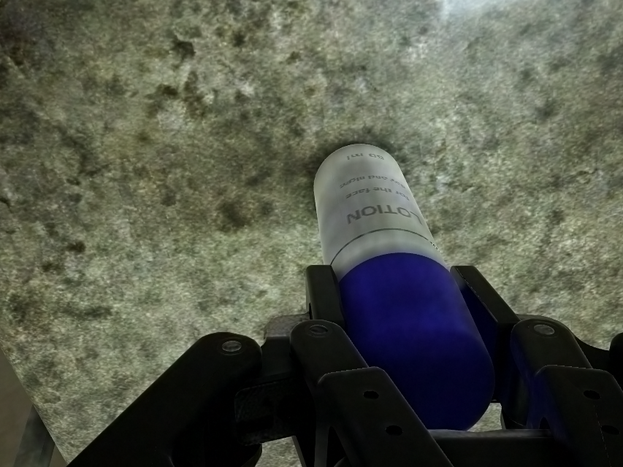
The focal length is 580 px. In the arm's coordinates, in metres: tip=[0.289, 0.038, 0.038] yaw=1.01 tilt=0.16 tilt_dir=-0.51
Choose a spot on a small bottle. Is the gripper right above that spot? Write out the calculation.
Small bottle: pixel (368, 205)
Where the gripper would land: (353, 191)
Offset right in the image: about -0.004 m
Offset up in the image: about 0.020 m (as if seen from straight overhead; perspective puts the point's pixel below the landing spot)
Image right, in the arm's axes = (cos(yaw), sin(yaw)) = (cos(1.01), sin(1.01)) = (0.532, 0.847)
Image up, in the arm's axes = (-sin(yaw), cos(yaw)) = (-0.847, 0.532)
Move = offset right * image right + offset up * image up = -0.004 * (0.532, 0.847) + 0.020 * (-0.847, 0.532) = (-0.019, 0.007) m
Target = tip + move = (0.289, 0.038) + (-0.019, 0.007) = (0.270, 0.045) m
Length of the move = sqrt((-0.019)^2 + 0.007^2) = 0.02025 m
Lined up (within 0.02 m)? 0.02025 >= 0.02, so no
